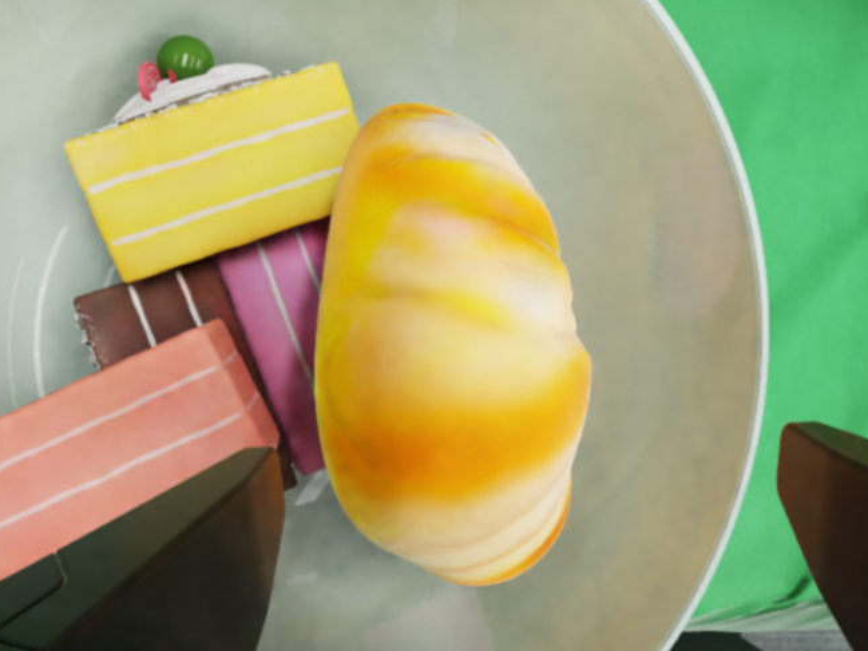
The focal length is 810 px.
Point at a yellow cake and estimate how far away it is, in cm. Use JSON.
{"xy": [218, 126], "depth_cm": 18.2}
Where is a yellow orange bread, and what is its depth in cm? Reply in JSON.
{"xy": [484, 479], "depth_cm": 14.0}
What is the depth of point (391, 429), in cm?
13.5
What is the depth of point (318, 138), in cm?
18.9
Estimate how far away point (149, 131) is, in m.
0.179
